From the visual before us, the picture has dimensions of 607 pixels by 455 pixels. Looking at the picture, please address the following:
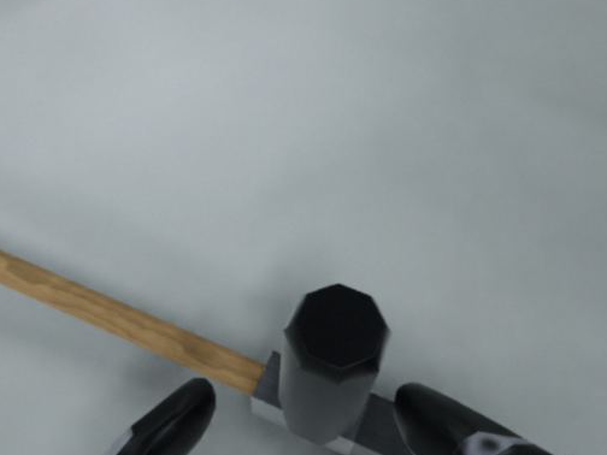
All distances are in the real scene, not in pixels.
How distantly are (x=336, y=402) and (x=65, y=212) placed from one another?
0.144 m

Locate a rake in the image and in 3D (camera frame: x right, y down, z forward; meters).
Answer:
(307, 386), at (0.001, 0.035, 0.127)

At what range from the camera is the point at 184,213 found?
0.735 feet

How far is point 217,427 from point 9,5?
253 millimetres

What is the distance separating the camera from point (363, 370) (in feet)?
0.393

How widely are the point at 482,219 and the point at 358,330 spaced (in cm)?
11.7

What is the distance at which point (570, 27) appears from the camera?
29.2cm

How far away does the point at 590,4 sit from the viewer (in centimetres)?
30.4

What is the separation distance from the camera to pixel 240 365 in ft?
0.558

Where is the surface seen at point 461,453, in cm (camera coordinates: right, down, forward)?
(2.8, 4.0, 10.4)

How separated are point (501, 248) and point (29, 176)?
7.35 inches

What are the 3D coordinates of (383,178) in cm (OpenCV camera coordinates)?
(3.2, -2.0, 23.4)

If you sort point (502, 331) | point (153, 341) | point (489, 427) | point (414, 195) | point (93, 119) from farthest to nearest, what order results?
1. point (93, 119)
2. point (414, 195)
3. point (502, 331)
4. point (153, 341)
5. point (489, 427)

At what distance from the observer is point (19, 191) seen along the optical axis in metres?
0.230

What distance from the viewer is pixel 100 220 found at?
0.222 meters

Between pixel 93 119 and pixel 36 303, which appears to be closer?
pixel 36 303

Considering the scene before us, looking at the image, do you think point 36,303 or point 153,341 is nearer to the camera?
point 153,341

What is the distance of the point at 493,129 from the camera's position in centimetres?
25.0
